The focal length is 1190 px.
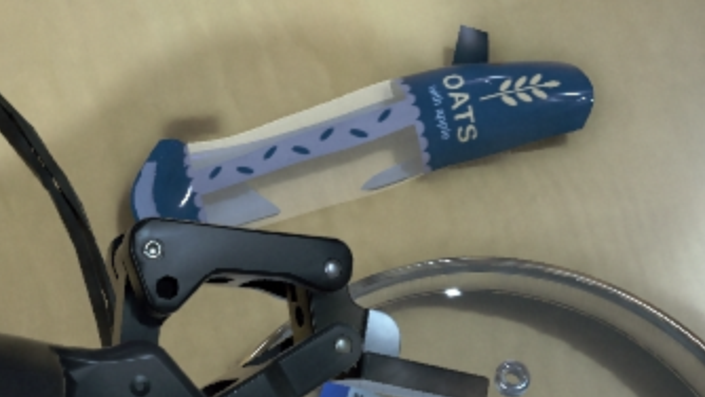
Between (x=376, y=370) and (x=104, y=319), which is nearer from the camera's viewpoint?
(x=376, y=370)

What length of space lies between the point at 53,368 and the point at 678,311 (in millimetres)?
240

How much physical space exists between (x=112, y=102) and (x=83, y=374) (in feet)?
0.600

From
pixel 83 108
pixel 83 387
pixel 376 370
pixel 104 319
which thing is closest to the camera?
pixel 83 387

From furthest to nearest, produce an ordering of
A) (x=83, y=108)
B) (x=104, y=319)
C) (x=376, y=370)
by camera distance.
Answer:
(x=83, y=108) → (x=104, y=319) → (x=376, y=370)

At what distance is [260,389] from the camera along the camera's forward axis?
0.949ft

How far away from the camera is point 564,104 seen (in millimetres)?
427

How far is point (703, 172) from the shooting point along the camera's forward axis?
43.8 centimetres

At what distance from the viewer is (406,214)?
433 mm

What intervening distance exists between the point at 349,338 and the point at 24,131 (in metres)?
0.098

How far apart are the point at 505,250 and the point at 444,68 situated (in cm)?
7.0

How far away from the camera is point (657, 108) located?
444mm

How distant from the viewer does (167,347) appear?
0.419 m

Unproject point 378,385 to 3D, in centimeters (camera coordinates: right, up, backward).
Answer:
(0.7, -4.9, -31.6)

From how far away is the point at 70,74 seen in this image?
1.461 ft

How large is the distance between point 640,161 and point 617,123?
0.016m

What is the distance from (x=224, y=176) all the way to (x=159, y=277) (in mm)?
135

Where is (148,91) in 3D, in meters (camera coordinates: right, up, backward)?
(-0.076, 0.040, -0.444)

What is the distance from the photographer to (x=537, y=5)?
0.454 meters

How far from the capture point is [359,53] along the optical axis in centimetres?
44.9

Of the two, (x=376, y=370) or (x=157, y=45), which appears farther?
(x=157, y=45)

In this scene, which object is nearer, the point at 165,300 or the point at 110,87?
the point at 165,300

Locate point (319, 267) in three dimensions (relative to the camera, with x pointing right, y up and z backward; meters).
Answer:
(-0.008, -0.017, -0.305)
